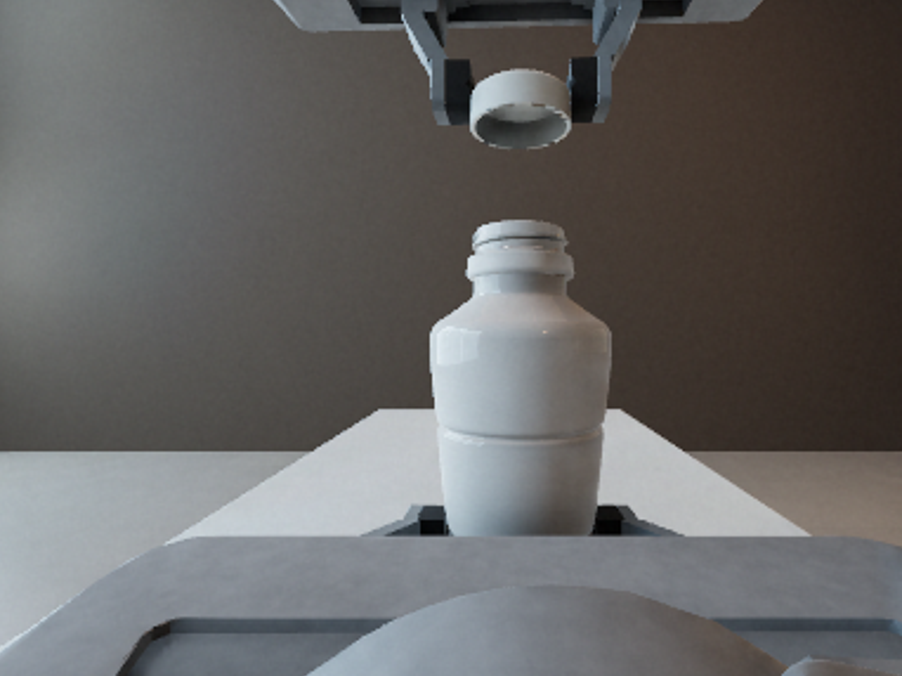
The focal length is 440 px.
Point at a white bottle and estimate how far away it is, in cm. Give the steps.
Pixel: (523, 438)
Edge pixels: (432, 378), (608, 378)
Size in the image = 608 - 432 = 176 px
Actual size ≈ 5.9 cm
Distance from the camera = focal length × actual size / size in the image = 440 × 5.9 / 176 = 14.8 cm
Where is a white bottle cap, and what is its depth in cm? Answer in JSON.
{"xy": [494, 121], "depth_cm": 18.4}
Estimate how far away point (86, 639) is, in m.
0.080
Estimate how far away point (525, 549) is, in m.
0.113
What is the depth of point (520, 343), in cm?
13.3
